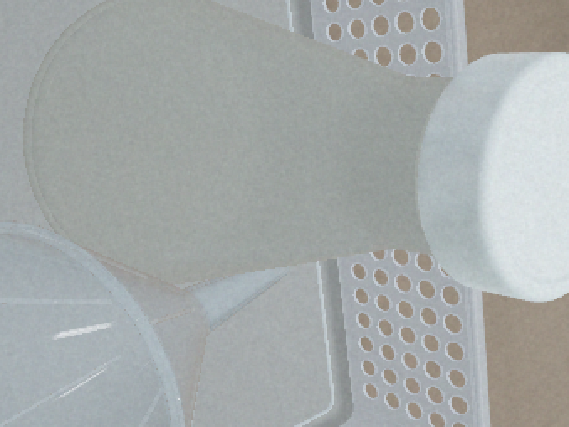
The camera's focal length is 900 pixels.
the point at column 559, row 69 distance to camera: 0.186m
which farther the small white round lid @ column 541, row 150 vs the clear plastic funnel @ column 15, row 412: The clear plastic funnel
distance between the small white round lid @ column 541, row 150 and the clear plastic funnel @ column 15, row 412: 0.189m
